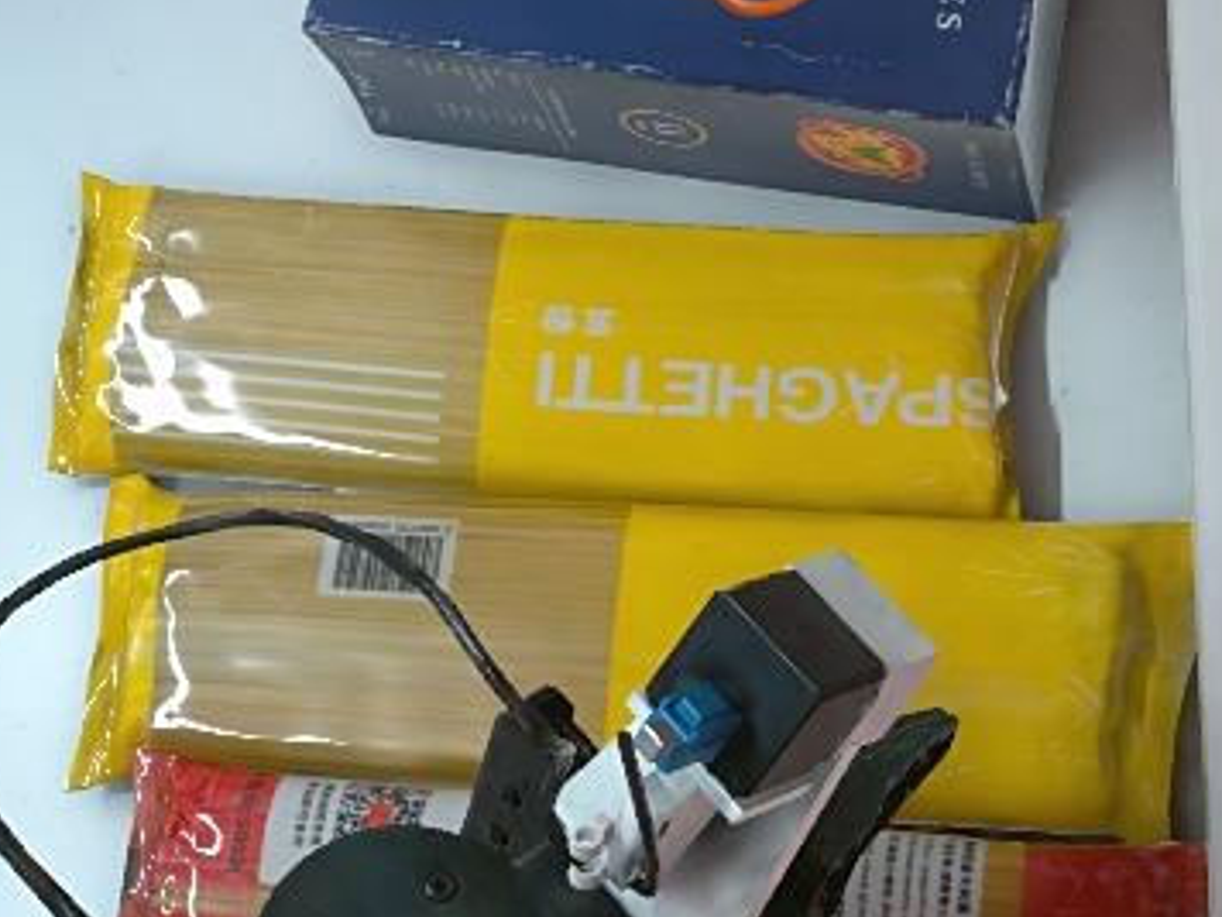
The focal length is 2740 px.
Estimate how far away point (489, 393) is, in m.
0.754
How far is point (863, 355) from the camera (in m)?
0.741
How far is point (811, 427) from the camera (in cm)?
73.8
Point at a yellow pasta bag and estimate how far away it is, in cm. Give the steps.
Position in the image: (811, 358)
Edges: (65, 325), (1008, 368)
Size in pixels = sqrt((1008 - 65)^2 + (368 - 325)^2) = 944 px
Actual size: about 26.7 cm
Depth = focal length * actual size / size in pixels = 2740 * 26.7 / 944 = 77.5 cm
